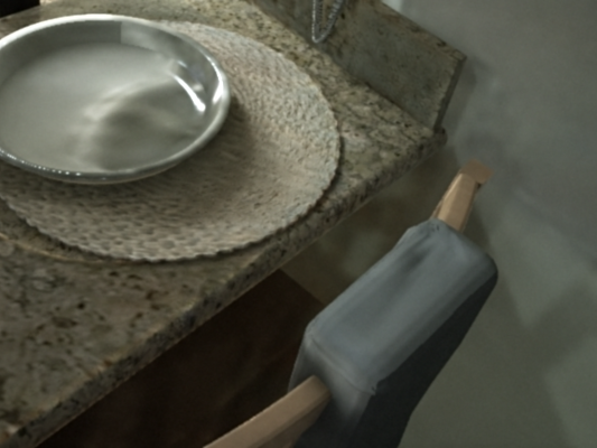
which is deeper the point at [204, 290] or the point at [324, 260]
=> the point at [324, 260]
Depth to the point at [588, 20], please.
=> 0.625 m
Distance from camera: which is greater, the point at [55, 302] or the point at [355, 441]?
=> the point at [55, 302]
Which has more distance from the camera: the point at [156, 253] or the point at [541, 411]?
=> the point at [541, 411]
